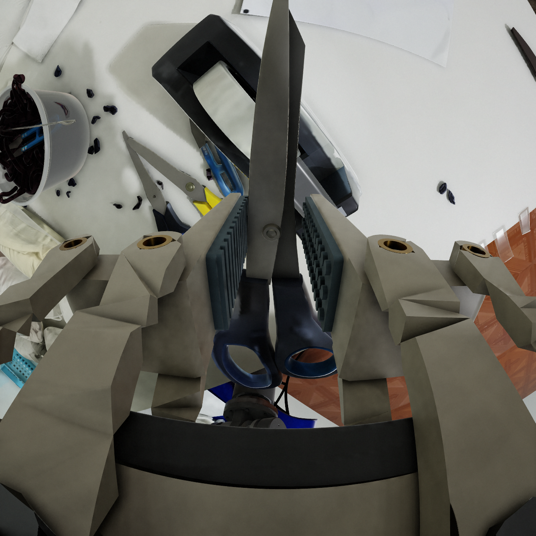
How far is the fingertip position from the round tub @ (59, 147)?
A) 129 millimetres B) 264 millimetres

B) 264 millimetres

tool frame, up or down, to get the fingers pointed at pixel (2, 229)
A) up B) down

B) down

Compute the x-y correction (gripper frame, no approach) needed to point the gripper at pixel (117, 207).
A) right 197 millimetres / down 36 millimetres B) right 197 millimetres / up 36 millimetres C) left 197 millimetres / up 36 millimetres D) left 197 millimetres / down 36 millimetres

D) left 197 millimetres / down 36 millimetres

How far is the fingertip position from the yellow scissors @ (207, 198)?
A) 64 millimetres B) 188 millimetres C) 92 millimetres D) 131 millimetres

B) 188 millimetres

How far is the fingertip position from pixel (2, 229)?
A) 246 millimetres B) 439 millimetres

B) 439 millimetres

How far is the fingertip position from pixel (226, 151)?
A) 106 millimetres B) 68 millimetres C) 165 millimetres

A) 106 millimetres

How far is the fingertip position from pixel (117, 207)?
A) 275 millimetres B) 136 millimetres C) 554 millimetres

A) 275 millimetres

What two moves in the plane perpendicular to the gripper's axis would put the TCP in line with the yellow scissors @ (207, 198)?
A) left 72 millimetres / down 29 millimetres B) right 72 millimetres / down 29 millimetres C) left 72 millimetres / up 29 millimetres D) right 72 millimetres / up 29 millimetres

A) left 72 millimetres / down 29 millimetres

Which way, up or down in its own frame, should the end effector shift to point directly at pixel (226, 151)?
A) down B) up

B) up

